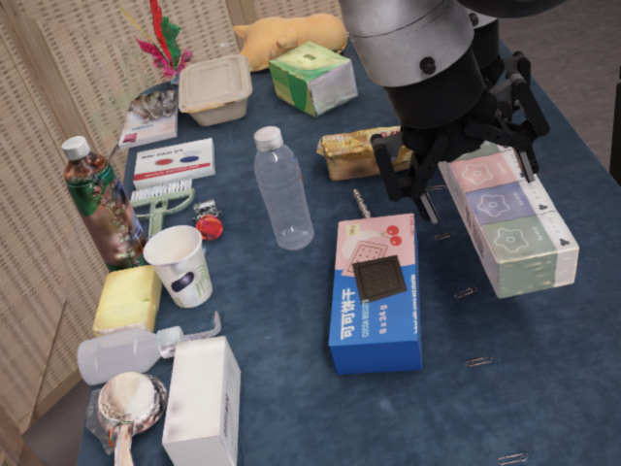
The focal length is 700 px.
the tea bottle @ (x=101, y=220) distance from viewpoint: 91.0 centimetres
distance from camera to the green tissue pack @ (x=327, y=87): 118.7 centimetres
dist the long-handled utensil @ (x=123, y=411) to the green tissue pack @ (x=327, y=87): 66.3 centimetres
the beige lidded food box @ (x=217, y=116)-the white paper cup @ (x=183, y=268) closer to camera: The white paper cup
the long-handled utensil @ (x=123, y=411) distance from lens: 74.0 centimetres
